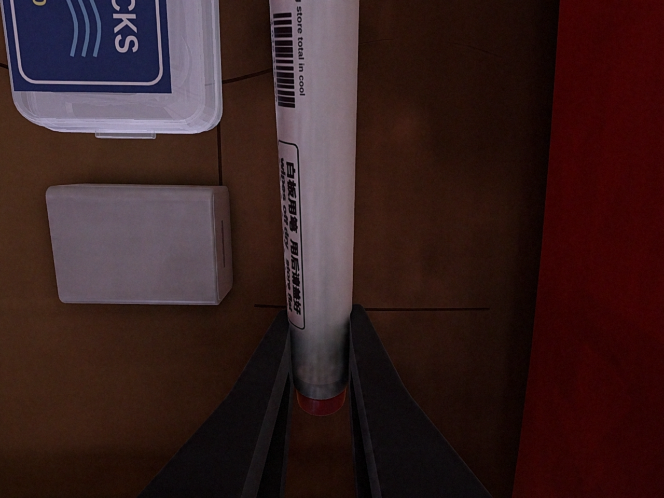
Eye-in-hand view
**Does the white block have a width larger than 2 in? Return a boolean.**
False

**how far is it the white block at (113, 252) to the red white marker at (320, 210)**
2.7 in

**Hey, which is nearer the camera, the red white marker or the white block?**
The red white marker

